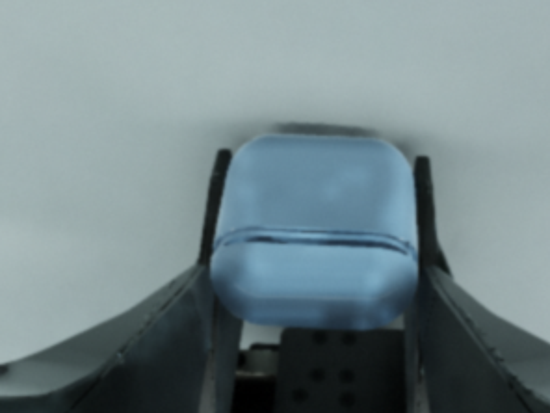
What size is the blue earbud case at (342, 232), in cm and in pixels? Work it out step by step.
Actual size ≈ 4.3 cm
Endpoints: (217, 228), (416, 235)
Apparent size = √((416 - 217)² + (235 - 228)²) = 199 px
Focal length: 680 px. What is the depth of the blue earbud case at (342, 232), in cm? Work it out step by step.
Depth = focal length × actual size / apparent size = 680 × 4.3 / 199 = 14.7 cm
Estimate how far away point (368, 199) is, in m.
0.147
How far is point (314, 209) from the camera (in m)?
0.144
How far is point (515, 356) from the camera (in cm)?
8.7
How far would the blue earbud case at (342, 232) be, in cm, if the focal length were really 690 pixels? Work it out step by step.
Depth = focal length × actual size / apparent size = 690 × 4.3 / 199 = 14.9 cm
